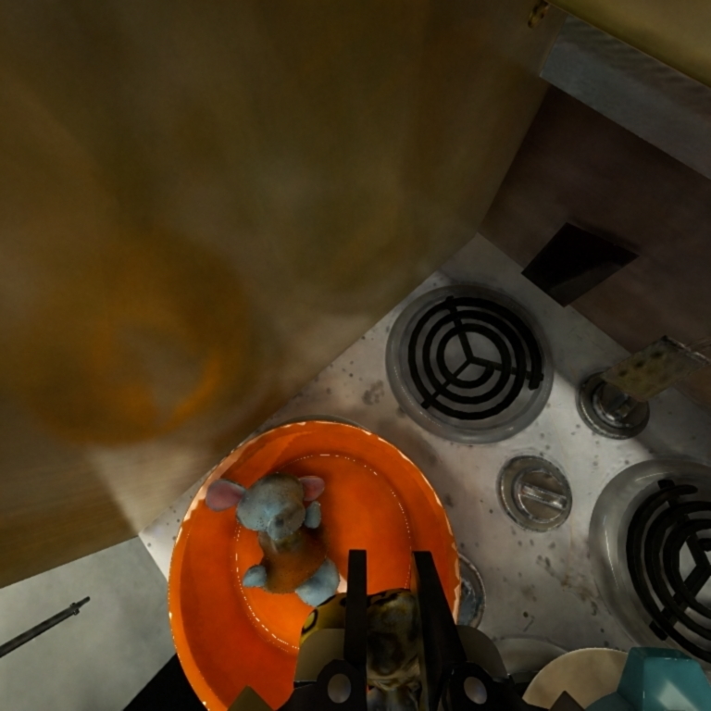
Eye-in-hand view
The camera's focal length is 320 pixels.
Exercise: find the lateral displacement from the fingertips to the hob knob near (529, 489). Measure in cm. -> right 10.8
Robot, how far forward along the tool axis is the hob knob near (529, 489) from your fingertips? Measure in cm. -> 9.6
